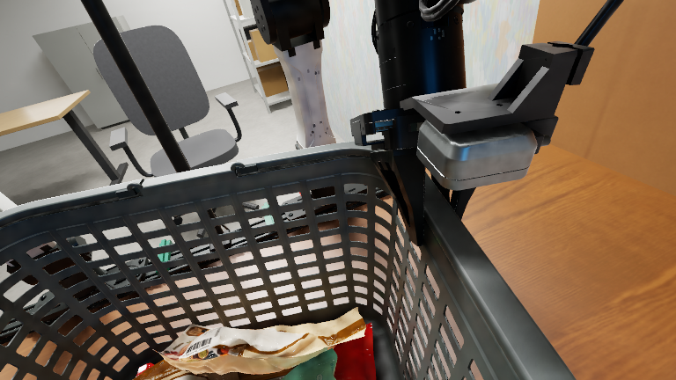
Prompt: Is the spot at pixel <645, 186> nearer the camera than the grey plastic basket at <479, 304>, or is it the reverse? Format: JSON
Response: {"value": "grey plastic basket at <479, 304>"}

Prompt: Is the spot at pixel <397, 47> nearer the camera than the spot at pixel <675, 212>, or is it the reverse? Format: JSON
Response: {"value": "spot at pixel <397, 47>"}

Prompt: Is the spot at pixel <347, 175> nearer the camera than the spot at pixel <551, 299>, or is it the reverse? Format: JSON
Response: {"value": "spot at pixel <347, 175>"}

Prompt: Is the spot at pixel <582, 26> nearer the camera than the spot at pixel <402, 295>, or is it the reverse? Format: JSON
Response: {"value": "spot at pixel <402, 295>"}

